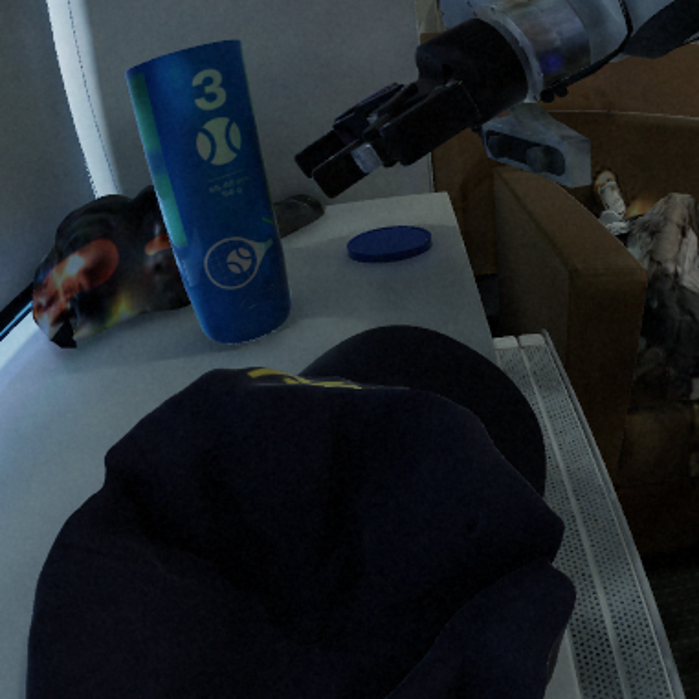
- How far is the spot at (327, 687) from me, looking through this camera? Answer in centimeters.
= 14.6
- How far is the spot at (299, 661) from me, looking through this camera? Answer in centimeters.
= 16.0
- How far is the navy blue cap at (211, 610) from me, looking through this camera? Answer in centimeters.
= 16.4
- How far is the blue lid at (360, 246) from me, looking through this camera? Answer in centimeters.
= 48.3
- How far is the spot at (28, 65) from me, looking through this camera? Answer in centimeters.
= 47.7
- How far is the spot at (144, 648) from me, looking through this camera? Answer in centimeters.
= 12.9
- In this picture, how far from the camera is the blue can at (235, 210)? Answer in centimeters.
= 32.3
